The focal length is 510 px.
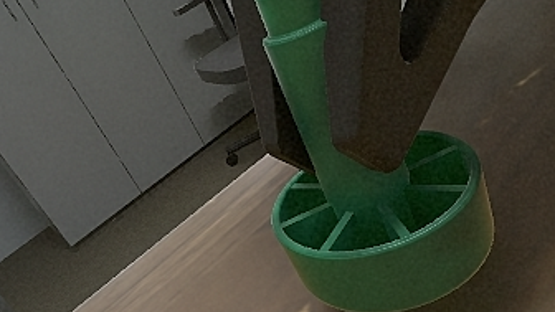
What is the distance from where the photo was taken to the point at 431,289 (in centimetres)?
7.4

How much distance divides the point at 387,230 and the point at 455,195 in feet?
0.04

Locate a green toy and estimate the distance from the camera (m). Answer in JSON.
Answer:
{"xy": [349, 261], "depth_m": 0.072}

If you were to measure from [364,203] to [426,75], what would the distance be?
21mm

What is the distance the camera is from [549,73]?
143mm

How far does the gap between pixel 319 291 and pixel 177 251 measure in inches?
2.76

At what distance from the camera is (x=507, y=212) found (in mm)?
105

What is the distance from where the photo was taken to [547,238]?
0.313ft

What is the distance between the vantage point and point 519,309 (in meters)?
0.09

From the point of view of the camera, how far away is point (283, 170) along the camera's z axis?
156mm

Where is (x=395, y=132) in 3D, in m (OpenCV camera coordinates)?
(0.016, -0.003, 0.074)

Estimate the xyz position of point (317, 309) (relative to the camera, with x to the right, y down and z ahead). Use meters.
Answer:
(0.007, 0.031, 0.101)

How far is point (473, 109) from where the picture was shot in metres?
0.14

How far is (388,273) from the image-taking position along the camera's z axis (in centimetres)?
7.2
